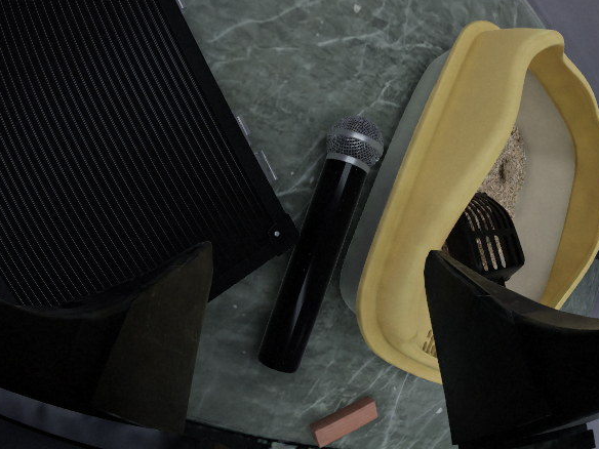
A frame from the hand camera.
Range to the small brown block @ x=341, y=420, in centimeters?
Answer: 36.3 centimeters
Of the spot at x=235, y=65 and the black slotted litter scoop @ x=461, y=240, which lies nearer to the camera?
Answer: the spot at x=235, y=65
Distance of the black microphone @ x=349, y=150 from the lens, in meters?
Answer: 0.311 meters
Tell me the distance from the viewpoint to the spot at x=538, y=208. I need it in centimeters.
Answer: 44.5 centimeters
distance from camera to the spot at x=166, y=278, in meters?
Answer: 0.109 meters
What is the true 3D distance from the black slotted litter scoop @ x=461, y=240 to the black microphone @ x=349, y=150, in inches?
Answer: 5.9 inches
